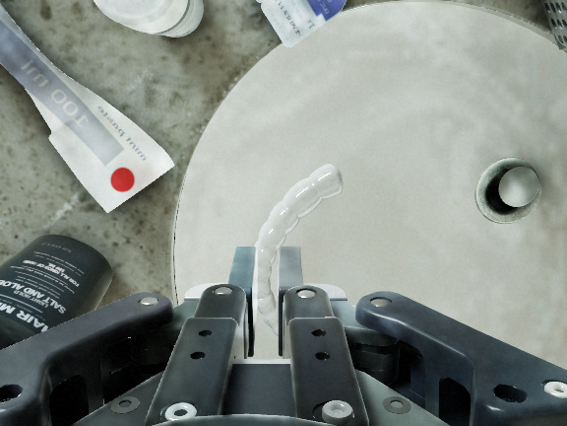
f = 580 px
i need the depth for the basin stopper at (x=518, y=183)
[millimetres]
I'd say 518 mm.
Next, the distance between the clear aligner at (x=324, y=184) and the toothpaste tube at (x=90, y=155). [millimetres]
Looks like 204 mm.
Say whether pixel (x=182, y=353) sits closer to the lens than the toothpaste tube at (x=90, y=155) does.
Yes
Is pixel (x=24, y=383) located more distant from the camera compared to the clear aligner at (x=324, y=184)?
No
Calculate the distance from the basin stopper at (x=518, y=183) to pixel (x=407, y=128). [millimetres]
114 mm or so.
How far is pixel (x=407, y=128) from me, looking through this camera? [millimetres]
Roughly 501 mm from the viewpoint.
